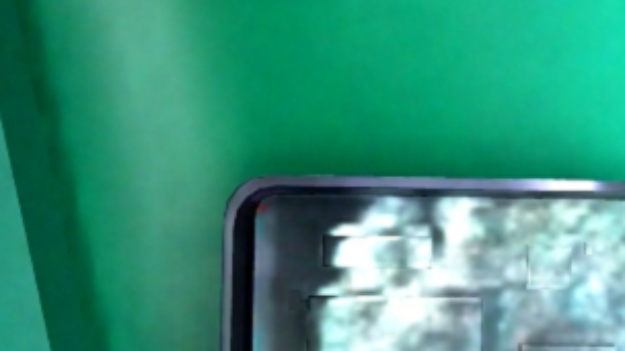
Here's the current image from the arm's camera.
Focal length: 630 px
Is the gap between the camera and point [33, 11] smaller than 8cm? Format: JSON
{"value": false}

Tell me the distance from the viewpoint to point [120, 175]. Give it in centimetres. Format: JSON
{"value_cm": 11.8}

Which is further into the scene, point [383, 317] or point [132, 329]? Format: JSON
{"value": "point [132, 329]"}

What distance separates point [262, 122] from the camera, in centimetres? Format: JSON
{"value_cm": 11.6}

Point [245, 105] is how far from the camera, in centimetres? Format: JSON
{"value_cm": 11.7}

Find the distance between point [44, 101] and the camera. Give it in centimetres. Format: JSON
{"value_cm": 12.2}

